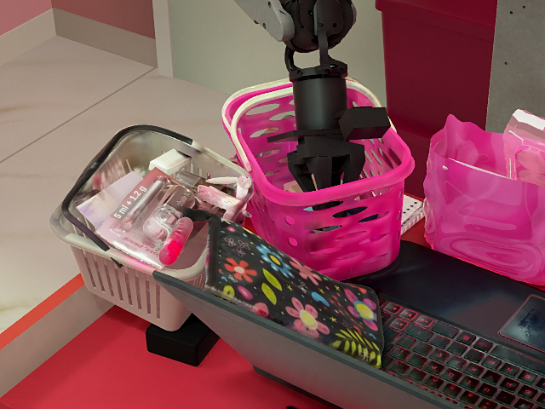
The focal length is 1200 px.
which nearer the basket at (81, 184) or the surface at (436, 34): the basket at (81, 184)
Euclidean the basket at (81, 184)–the surface at (375, 122): 0.30 metres
the surface at (375, 122) depth from viewpoint: 1.18 metres
the surface at (302, 260) camera distance: 1.25 metres
closer to viewer the surface at (421, 45) vs the surface at (310, 223): the surface at (310, 223)
the surface at (87, 279) distance from the surface at (401, 296): 0.33 metres
depth reading for the surface at (87, 279): 1.20 metres
d(the surface at (302, 260), the surface at (310, 223)): 0.05 metres
